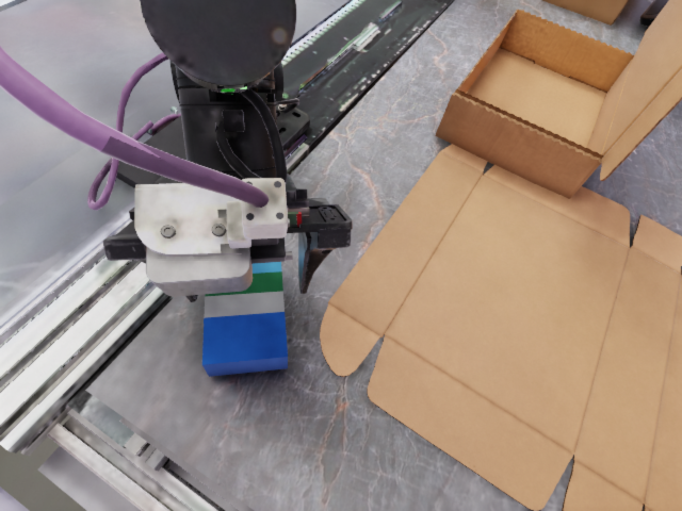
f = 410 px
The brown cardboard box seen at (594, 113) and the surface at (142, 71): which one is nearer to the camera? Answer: surface at (142, 71)
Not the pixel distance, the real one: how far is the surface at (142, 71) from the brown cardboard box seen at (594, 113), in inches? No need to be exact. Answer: 23
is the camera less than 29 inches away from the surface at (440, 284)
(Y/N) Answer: Y
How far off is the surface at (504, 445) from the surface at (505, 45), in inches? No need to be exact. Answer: 23
